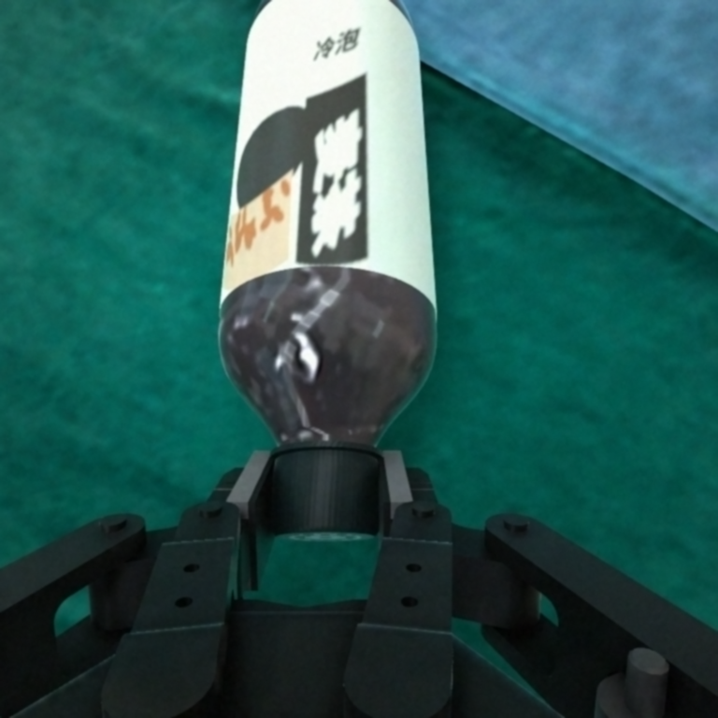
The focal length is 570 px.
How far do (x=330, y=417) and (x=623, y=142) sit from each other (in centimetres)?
19.8

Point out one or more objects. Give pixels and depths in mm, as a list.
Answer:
- dark brown bottle (366,302): 142 mm

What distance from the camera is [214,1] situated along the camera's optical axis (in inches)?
10.06

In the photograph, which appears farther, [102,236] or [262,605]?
[102,236]

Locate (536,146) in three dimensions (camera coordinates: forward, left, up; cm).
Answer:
(25.1, -7.8, 9.4)

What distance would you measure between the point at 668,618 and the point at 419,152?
14.4 cm

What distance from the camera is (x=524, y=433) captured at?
241 millimetres

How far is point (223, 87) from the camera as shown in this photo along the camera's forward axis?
0.825 ft

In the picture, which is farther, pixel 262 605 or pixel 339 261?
pixel 339 261

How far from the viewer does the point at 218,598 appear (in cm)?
8.2

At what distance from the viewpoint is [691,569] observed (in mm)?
236

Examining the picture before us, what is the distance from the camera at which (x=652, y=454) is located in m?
0.240

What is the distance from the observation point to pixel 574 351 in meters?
0.243

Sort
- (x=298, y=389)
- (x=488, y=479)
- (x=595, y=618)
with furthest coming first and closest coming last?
(x=488, y=479) > (x=298, y=389) > (x=595, y=618)

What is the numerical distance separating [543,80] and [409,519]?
0.221 m

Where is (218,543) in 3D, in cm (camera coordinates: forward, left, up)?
(9.7, 2.4, -3.2)

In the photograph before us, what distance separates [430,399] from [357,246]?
110 mm

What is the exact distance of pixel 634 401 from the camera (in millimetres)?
242
